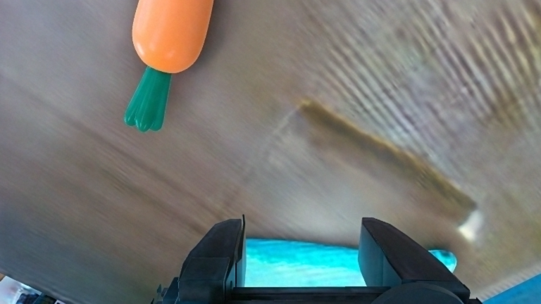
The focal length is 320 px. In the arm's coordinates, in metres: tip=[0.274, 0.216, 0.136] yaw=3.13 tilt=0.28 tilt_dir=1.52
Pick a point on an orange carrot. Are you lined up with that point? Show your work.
Orange carrot: pixel (156, 36)
Spot straight below the gripper: (295, 164)
Gap right in the image ≈ -0.062 m
Gap up in the image ≈ 0.079 m
Image right, in the arm's axes = (cos(yaw), sin(yaw)) = (cos(3.13), sin(3.13)) = (-1.000, 0.012)
Image up, in the arm's axes = (-sin(yaw), cos(yaw)) = (-0.012, -1.000)
Move = gap right × image right + gap up × image up = -0.062 × (-1.000, 0.012) + 0.079 × (-0.012, -1.000) = (0.061, -0.080) m
Goal = tip + move = (0.274, 0.216) + (0.061, -0.080) = (0.335, 0.136) m
Length of the move = √(0.061² + (-0.080)²) = 0.101 m
Lined up (within 0.02 m)? 0.101 ≥ 0.02, so no
